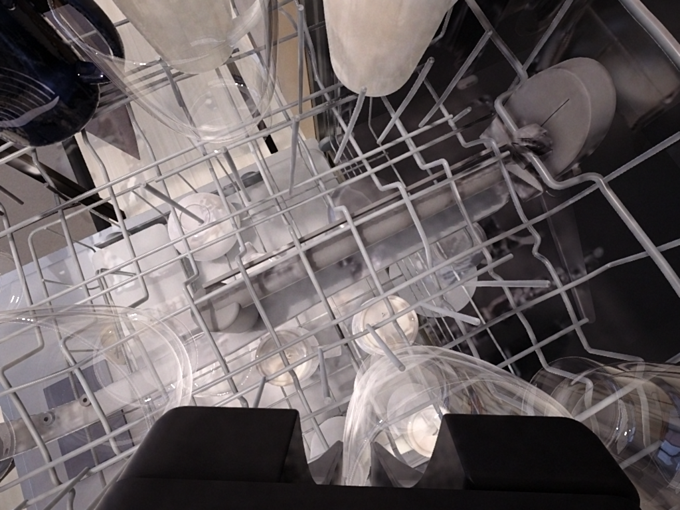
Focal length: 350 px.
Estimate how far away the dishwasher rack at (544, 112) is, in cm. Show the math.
True size ≈ 39.1 cm
Edge pixels: (27, 305), (602, 139)
Size in pixels = √((602 − 27)² + (305 − 139)²) = 598 px
Distance = focal length × true size / size in pixels = 350 × 39.1 / 598 = 22.9 cm
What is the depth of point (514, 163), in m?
0.248
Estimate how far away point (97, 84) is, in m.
0.270
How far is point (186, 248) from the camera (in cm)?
26.2
